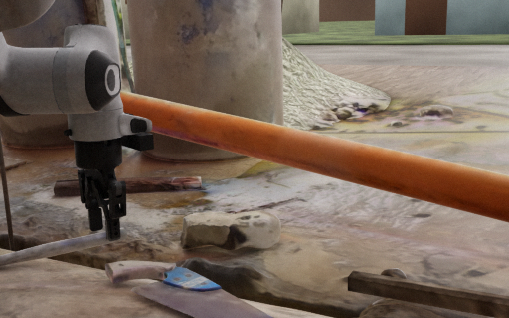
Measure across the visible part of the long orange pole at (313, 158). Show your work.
Physical size ≈ 8.1 cm
Edges: (310, 171), (320, 134)
Apparent size = √((320 - 310)² + (171 - 134)²) = 38 px
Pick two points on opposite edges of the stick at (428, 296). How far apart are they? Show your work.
Physical size ≈ 3.9 cm
Edges: (427, 305), (430, 283)
Apparent size = √((430 - 427)² + (305 - 283)²) = 22 px
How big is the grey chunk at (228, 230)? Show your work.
Physical size ≈ 23.7 cm
Edges: (182, 231), (280, 229)
Apparent size = √((280 - 182)² + (231 - 229)²) = 98 px
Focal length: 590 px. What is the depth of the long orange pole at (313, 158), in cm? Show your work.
Distance = focal length · physical size / apparent size = 590 · 8.1 / 38 = 125.8 cm
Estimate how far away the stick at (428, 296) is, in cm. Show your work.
Distance = focal length · physical size / apparent size = 590 · 3.9 / 22 = 104.6 cm
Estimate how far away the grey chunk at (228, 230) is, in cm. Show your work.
Distance = focal length · physical size / apparent size = 590 · 23.7 / 98 = 142.7 cm
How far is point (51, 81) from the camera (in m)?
0.808
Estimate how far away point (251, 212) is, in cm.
137.7
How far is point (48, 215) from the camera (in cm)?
162.4
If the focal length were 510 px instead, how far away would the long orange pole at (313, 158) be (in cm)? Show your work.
Distance = focal length · physical size / apparent size = 510 · 8.1 / 38 = 108.7 cm
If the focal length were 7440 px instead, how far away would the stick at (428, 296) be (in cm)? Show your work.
Distance = focal length · physical size / apparent size = 7440 · 3.9 / 22 = 1318.9 cm
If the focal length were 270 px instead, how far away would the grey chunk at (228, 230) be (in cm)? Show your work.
Distance = focal length · physical size / apparent size = 270 · 23.7 / 98 = 65.3 cm
